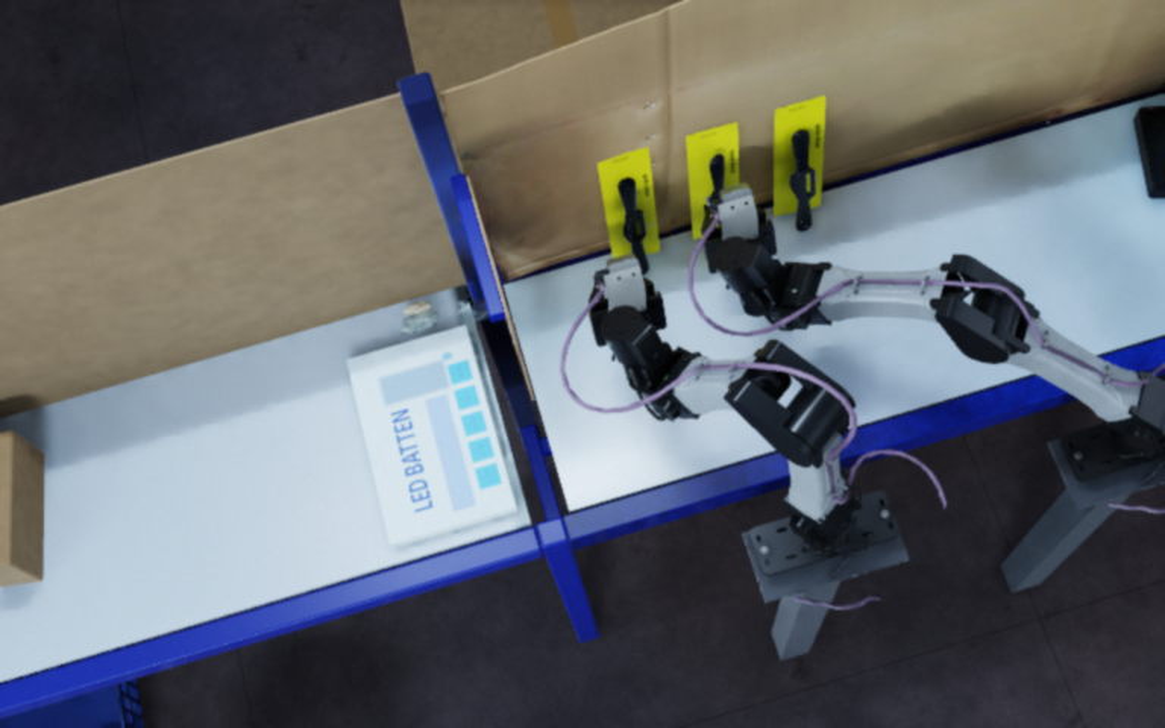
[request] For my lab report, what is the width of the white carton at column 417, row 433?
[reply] 0.19 m.
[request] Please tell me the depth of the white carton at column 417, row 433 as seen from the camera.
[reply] 2.04 m.
